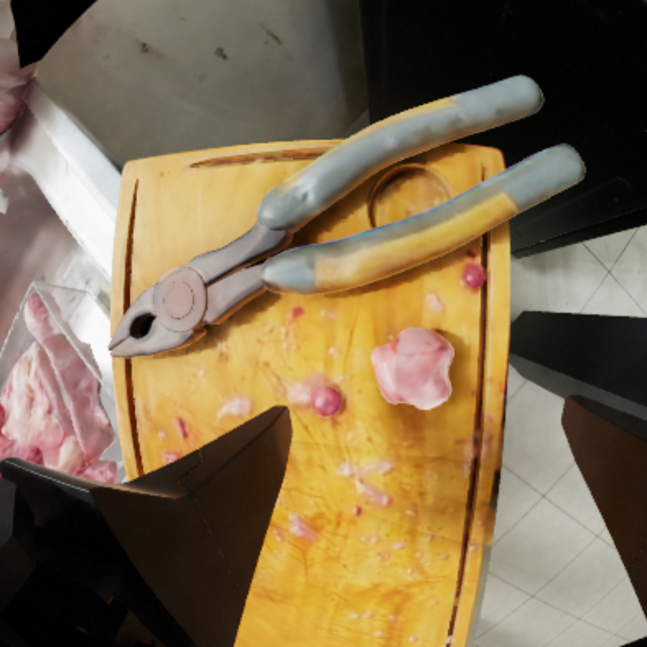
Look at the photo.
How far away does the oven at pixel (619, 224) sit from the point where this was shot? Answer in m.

The oven at pixel (619, 224) sits about 0.378m away.

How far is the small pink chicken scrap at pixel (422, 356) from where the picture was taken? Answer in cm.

Maybe 12.6cm.

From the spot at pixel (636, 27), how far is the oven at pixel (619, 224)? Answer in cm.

Straight line: 30.7cm.

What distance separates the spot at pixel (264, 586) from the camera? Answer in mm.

I'd estimate 161mm.

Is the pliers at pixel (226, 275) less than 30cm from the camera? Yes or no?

Yes.

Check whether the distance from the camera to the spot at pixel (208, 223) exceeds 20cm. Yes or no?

No.

